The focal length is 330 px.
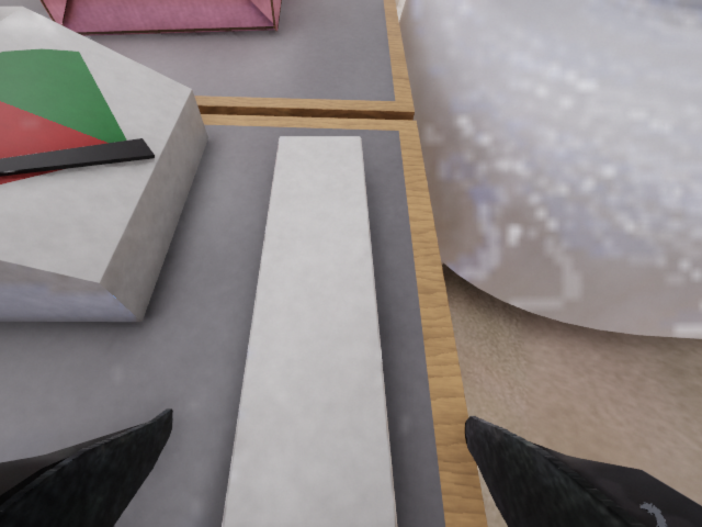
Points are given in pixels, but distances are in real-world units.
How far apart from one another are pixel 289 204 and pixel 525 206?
0.203 m

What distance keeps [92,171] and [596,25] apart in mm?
345

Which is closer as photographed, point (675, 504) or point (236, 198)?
point (675, 504)

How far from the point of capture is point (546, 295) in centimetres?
31.4

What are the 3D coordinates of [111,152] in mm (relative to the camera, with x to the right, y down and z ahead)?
(-93, -43, 119)

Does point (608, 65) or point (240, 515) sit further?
point (608, 65)

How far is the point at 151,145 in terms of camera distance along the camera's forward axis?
13.4cm

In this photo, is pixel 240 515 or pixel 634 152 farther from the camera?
pixel 634 152

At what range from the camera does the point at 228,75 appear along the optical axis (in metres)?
0.235

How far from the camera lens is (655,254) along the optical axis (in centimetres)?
24.0

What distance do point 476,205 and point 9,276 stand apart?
0.960 feet

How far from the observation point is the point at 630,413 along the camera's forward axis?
35.3cm

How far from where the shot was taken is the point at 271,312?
10.2cm

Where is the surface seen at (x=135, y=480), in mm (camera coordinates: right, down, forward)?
(-44, 44, 63)

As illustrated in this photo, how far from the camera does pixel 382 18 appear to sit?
0.306 m

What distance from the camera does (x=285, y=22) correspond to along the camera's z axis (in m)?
0.294

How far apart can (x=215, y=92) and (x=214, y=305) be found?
16.9 cm
